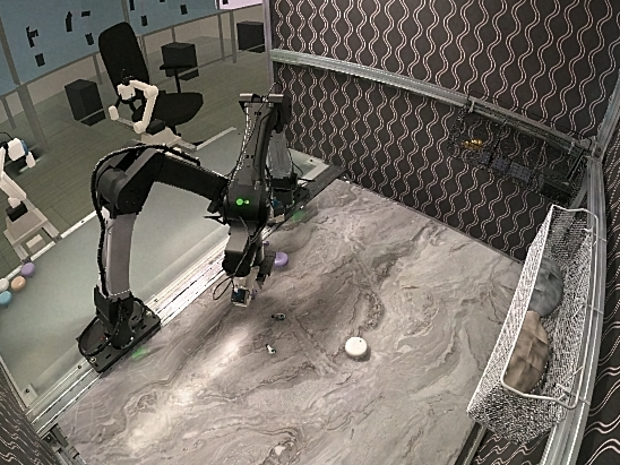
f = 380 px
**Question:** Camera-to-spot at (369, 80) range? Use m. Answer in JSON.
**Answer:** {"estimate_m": 1.038}

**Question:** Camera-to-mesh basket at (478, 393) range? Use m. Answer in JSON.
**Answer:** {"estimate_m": 0.418}

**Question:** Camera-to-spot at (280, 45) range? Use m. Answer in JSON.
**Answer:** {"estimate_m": 1.165}

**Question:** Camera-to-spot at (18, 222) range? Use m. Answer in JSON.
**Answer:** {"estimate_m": 0.974}

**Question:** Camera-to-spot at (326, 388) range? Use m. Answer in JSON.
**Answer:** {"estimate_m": 0.740}

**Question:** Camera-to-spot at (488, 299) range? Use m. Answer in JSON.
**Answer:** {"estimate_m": 0.926}

